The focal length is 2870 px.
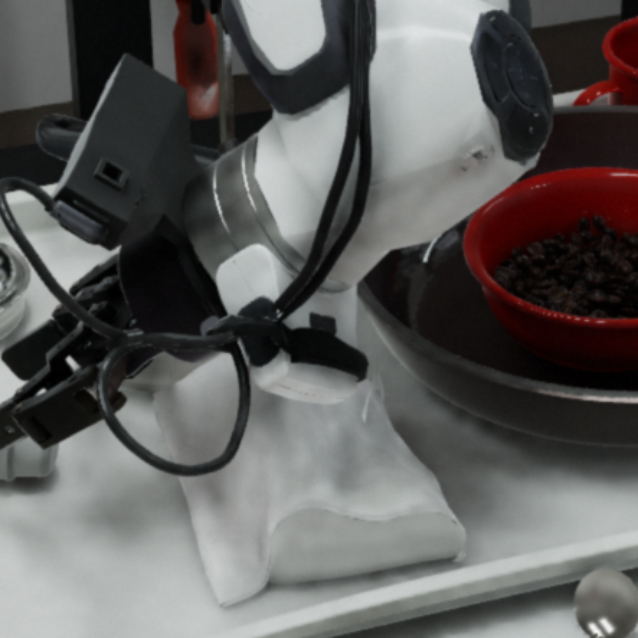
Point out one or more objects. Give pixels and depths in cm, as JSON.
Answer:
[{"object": "small metal ladle", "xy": [601, 601], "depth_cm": 141.7}]

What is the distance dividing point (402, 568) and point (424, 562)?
0.012 meters

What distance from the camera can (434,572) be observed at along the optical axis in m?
1.449

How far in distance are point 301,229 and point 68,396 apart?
149mm

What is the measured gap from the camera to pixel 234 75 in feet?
10.682

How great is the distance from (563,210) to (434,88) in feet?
1.165

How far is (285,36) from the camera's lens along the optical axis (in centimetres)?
135.6

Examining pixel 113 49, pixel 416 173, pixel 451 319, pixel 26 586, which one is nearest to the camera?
pixel 416 173

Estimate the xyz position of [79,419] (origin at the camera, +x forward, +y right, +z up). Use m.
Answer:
(1.418, -0.118, -0.050)

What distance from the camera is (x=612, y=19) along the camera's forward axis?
132.53 inches

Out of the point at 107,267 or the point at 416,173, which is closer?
the point at 416,173

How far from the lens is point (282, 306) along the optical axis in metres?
1.352

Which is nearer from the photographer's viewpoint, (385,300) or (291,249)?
(291,249)

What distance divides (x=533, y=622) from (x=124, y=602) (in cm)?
20.4

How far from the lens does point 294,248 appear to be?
4.482 ft

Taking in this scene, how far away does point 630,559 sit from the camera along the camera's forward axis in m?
1.430

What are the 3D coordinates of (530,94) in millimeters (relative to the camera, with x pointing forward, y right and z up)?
(1344, 99, 105)

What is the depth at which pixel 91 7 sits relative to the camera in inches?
114.29
